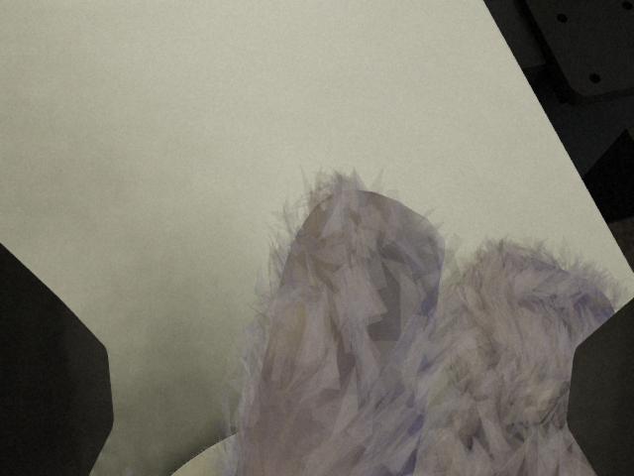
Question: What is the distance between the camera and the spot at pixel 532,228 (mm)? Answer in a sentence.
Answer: The range from the camera to the spot at pixel 532,228 is 307 millimeters.

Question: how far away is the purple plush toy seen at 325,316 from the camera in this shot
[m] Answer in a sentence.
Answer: The purple plush toy seen at 325,316 is at a depth of 0.139 meters.

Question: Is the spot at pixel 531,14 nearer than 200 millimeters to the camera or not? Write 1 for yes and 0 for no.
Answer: 0

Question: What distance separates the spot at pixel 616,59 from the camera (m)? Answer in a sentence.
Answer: The estimated depth of the spot at pixel 616,59 from the camera is 0.373 meters.

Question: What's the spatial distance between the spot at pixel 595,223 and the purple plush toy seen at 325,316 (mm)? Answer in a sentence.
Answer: The Euclidean distance from the spot at pixel 595,223 to the purple plush toy seen at 325,316 measures 210 millimeters.

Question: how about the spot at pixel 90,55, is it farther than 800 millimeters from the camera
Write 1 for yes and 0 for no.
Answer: 0

